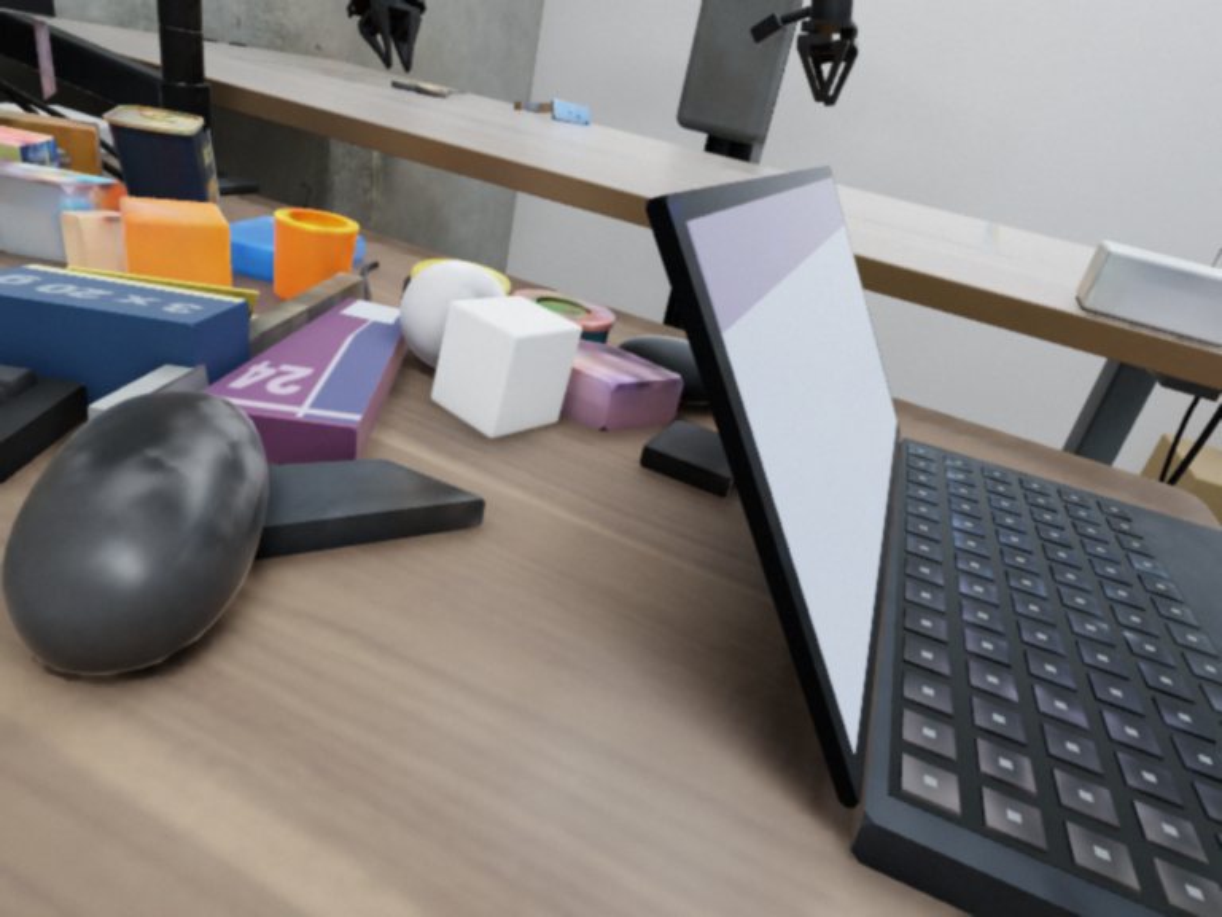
The actual length of the dark grey computer mouse @ (179, 464) is close to 3.9 inches.
The real width of the small white box @ (503, 351) is roughly 2.8 inches.
Side to side, the width of the dark grey computer mouse @ (179, 464) is about 2.7 inches.
